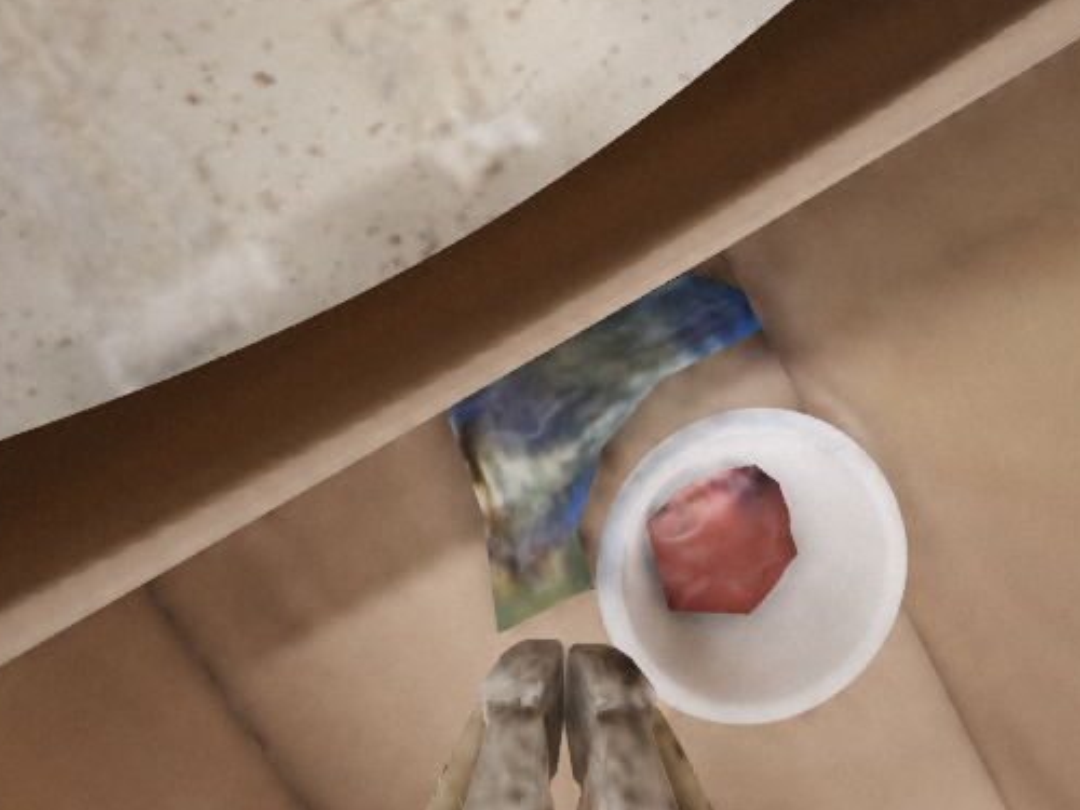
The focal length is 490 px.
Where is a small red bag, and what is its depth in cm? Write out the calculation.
Pixel: (737, 558)
Edge pixels: (707, 477), (743, 615)
Apparent span = √((743 − 707)² + (615 − 477)²) = 143 px
Real span ≈ 7.3 cm
Depth = focal length × real span ÷ apparent span = 490 × 7.3 ÷ 143 = 25.0 cm
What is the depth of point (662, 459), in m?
0.202
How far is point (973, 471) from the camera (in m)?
0.171
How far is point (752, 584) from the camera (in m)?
0.239
